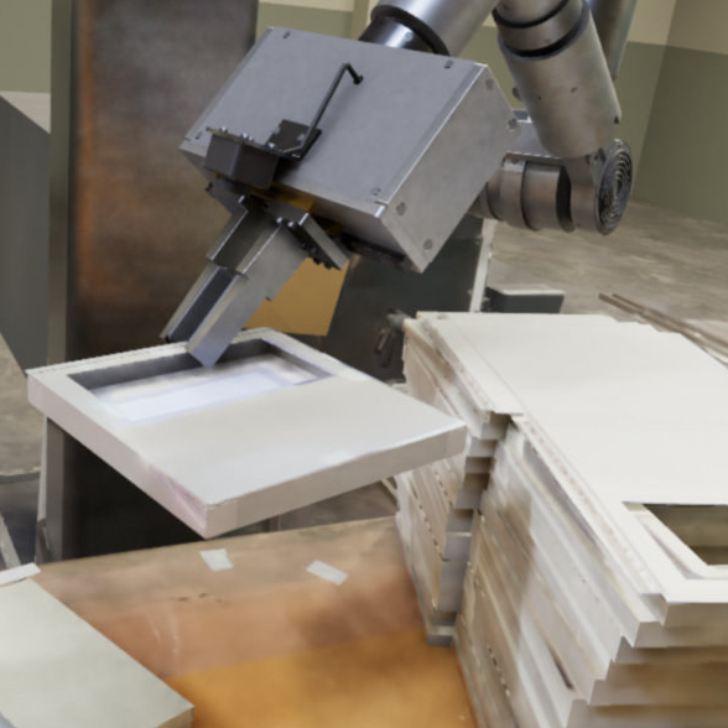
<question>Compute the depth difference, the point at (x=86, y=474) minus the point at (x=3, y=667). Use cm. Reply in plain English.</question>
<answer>The gap is 40.6 centimetres.</answer>
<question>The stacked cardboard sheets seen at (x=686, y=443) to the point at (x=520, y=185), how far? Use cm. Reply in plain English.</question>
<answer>My estimate is 37.6 centimetres.</answer>
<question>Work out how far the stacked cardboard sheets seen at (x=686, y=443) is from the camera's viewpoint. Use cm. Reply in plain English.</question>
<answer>It's 45.2 centimetres away.</answer>
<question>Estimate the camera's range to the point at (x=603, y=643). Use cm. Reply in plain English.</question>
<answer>37.3 centimetres from the camera.</answer>
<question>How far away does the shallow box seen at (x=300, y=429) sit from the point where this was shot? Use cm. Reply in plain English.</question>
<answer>Approximately 39.0 centimetres.</answer>
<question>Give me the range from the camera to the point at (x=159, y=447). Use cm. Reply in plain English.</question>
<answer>I'd estimate 36.1 centimetres.</answer>
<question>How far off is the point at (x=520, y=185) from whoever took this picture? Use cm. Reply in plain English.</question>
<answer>Roughly 78.4 centimetres.</answer>
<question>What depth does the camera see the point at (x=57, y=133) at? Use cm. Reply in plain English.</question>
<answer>81.1 centimetres or so.</answer>
